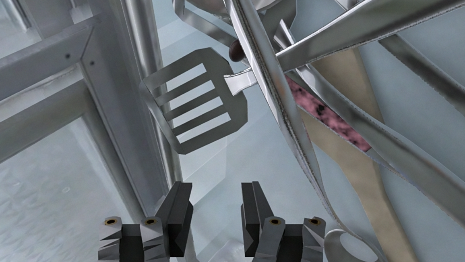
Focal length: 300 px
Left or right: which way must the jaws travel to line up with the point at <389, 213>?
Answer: I'm going with right.
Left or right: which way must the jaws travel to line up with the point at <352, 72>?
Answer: I'm going with right.
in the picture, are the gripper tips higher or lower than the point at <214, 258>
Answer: The gripper tips are higher in the picture.
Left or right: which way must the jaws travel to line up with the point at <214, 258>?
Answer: I'm going with left.
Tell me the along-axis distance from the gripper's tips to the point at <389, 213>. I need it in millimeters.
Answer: Around 25 millimeters forward.
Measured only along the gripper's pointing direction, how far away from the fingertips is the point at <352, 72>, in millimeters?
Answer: 12 millimeters from the fingertips.
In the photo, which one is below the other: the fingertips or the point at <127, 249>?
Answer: In the photo, the point at <127, 249> is below the fingertips.
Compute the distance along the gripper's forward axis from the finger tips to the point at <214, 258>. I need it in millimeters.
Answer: Roughly 283 millimeters.
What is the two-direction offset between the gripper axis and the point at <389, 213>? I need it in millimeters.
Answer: The gripper should go 140 millimeters right and 28 millimeters down.
